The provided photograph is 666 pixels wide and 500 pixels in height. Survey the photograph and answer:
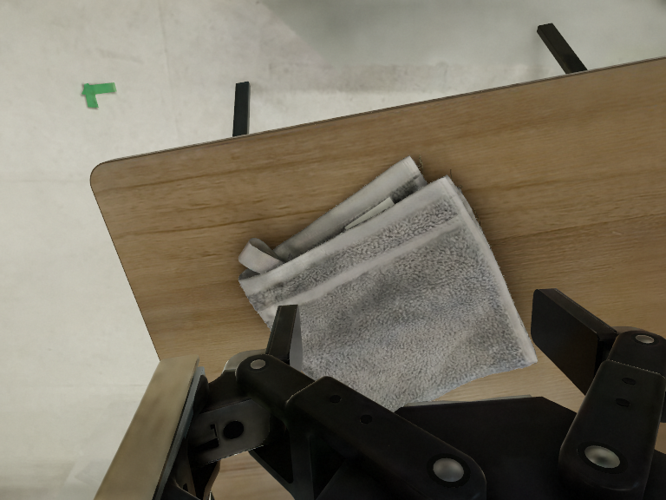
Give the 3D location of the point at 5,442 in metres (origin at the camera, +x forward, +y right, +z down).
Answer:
(1.321, -1.039, 0.609)

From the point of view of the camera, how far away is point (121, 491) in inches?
2.69

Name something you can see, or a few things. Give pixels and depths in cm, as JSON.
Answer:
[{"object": "grey towel", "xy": [429, 313], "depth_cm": 31.4}]

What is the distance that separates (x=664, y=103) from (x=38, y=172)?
119.1 cm

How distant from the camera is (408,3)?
2.881 ft

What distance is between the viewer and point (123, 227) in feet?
1.034

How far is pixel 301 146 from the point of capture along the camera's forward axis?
29.3cm

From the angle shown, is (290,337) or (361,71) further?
(361,71)

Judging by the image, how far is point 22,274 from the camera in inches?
43.66

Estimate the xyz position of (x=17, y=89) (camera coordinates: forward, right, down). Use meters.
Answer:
(0.942, -0.713, -0.362)

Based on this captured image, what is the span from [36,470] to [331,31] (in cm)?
160.7

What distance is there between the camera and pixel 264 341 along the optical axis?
352mm

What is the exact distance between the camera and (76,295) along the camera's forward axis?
3.711ft

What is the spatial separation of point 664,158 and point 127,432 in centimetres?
36.3

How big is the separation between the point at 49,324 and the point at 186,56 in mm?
825

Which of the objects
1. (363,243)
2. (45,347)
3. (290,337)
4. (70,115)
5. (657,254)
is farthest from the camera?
(45,347)

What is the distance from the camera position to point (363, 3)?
34.60 inches
